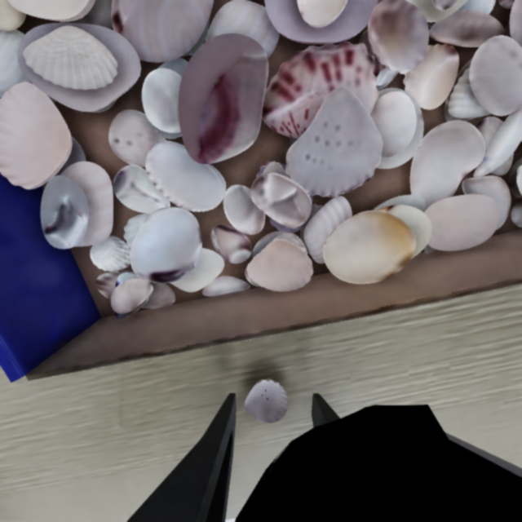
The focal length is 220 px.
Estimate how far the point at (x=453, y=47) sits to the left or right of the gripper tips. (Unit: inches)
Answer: right 2.5 inches
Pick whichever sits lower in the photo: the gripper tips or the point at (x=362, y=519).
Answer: the point at (x=362, y=519)
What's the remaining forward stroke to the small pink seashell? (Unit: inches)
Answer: approximately 0.4 inches
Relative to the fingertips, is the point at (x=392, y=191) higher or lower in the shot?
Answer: higher
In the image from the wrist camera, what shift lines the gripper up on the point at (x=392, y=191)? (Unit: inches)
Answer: right 2.0 inches, up 4.1 inches
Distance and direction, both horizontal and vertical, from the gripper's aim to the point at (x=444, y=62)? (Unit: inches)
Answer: right 2.4 inches, up 5.9 inches
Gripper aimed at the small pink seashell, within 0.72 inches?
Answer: yes
